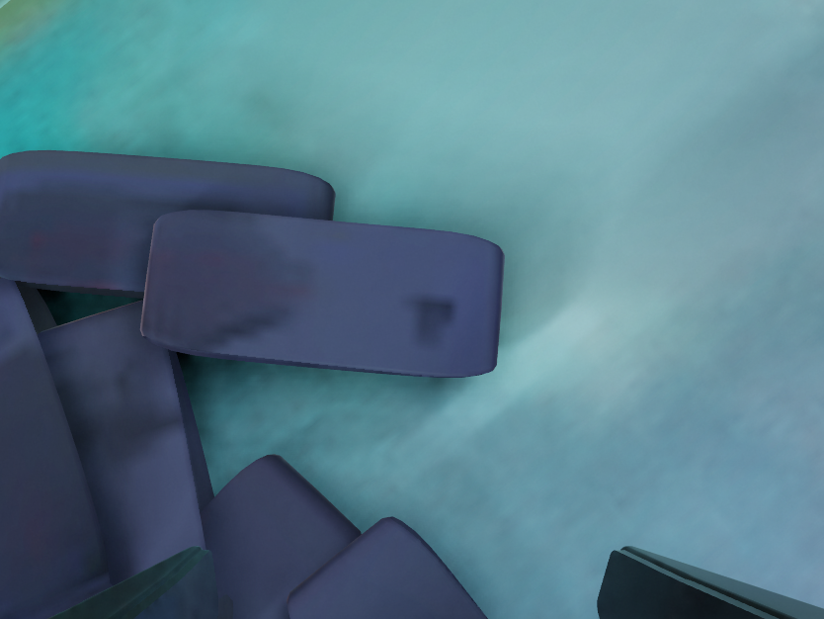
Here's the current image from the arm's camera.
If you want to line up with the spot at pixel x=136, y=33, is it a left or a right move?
I'd say left.

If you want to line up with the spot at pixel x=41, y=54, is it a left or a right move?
I'd say left.

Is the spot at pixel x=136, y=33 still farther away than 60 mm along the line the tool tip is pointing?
yes

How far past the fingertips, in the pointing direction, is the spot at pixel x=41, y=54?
120 mm forward.

